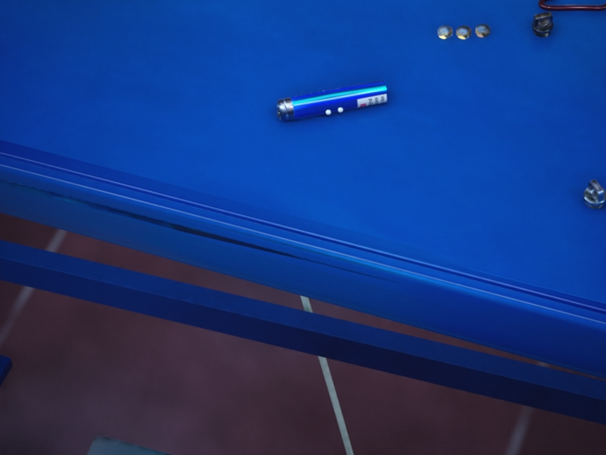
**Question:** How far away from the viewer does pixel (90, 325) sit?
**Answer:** about 2.05 meters

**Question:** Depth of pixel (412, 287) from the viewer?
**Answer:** about 0.95 meters

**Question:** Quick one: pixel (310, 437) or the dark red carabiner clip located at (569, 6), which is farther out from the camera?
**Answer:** pixel (310, 437)

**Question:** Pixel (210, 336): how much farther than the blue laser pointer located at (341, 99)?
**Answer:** about 1.02 meters

